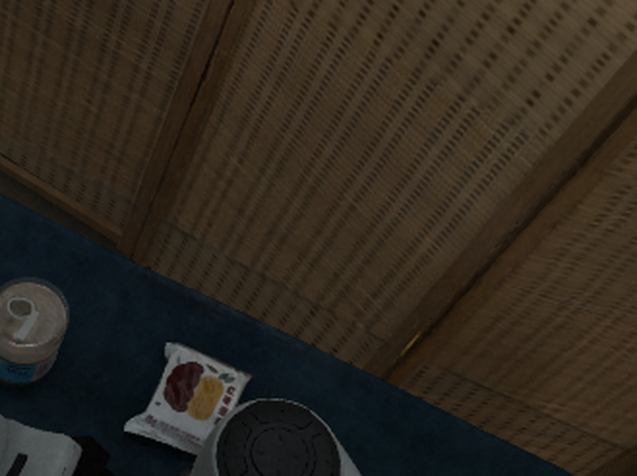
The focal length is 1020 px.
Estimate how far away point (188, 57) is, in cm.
154.5
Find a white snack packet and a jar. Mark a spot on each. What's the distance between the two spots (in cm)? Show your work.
White snack packet: pixel (182, 409), depth ≈ 96.4 cm
Jar: pixel (41, 370), depth ≈ 93.6 cm
Offset across the image ≈ 13.5 cm
Depth offset = 96.4 - 93.6 = 2.8 cm
Distance = √(offset across the image² + depth offset²) = √(13.5² + 2.8²) = 13.8 cm
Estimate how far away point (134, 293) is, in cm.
105.1
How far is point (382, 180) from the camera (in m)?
1.40
